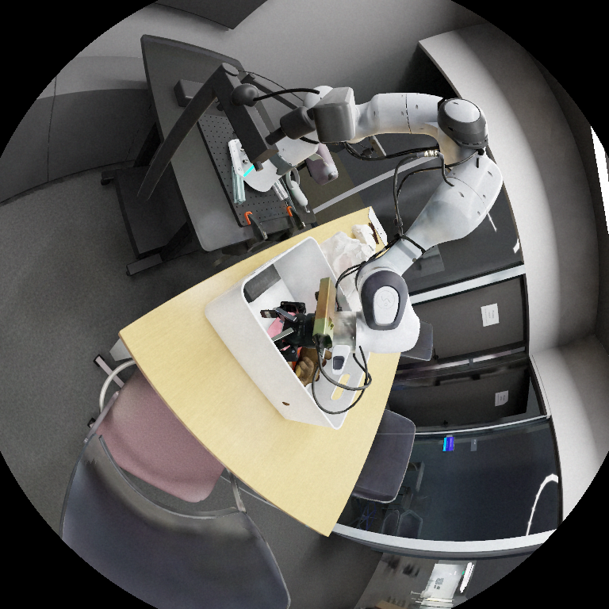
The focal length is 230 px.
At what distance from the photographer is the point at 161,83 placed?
420mm

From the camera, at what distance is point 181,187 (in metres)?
0.50

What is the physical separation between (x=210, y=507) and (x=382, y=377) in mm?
1445

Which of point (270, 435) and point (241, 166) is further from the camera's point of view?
point (241, 166)

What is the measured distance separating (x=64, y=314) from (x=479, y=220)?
5.477 ft

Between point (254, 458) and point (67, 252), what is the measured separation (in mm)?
1440

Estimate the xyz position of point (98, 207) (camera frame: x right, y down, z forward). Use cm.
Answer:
(-131.0, -61.9, 97.8)

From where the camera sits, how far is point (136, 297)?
1.14 meters

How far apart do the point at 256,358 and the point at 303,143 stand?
0.55 m

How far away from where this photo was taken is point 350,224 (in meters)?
1.22

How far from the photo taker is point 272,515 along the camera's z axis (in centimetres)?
137.8

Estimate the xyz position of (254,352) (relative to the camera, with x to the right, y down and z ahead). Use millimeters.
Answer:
(-96, 92, 433)

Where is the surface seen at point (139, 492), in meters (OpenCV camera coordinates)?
(-0.369, 0.423, 0.304)

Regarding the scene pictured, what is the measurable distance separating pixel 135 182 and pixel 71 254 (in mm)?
575

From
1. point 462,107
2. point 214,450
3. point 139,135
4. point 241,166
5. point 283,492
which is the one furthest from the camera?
point 139,135

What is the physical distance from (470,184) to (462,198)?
3.5 cm

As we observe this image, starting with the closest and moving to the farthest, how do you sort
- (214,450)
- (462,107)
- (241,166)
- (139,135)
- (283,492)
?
(462,107)
(214,450)
(283,492)
(241,166)
(139,135)

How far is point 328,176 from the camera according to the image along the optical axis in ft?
2.58

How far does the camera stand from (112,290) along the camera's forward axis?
1.03 metres

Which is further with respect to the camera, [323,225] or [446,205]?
[323,225]

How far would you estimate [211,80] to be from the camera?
0.20 meters

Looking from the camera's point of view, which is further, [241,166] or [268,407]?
[241,166]

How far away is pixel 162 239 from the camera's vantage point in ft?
3.76
